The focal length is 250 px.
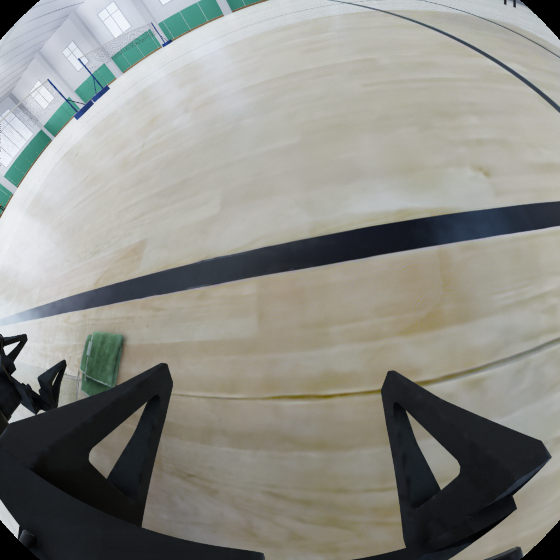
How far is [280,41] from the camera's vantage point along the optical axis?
0.767 meters

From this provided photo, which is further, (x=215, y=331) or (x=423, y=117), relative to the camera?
(x=423, y=117)

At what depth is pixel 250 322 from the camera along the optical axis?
0.871ft

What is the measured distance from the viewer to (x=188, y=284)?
0.317 m

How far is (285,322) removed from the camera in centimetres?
25.3

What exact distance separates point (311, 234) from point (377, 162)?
0.144m

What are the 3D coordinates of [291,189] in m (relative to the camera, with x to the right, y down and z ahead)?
(0.016, -0.122, 0.327)

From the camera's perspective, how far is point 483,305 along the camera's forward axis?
19.1 centimetres

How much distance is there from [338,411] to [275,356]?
0.266ft

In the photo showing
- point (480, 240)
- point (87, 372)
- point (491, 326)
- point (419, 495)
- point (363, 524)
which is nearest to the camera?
point (419, 495)

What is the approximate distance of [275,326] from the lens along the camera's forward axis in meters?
0.255

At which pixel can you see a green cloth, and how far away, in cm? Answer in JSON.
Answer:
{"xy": [105, 351], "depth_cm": 31.1}

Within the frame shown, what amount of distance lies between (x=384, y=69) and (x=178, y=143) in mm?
535

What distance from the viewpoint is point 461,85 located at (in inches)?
13.03

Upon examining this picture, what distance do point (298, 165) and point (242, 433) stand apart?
1.146 feet

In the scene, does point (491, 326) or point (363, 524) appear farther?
point (491, 326)

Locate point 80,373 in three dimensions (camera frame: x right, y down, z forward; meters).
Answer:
(-0.349, 0.163, 0.327)

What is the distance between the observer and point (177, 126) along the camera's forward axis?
58.5 centimetres
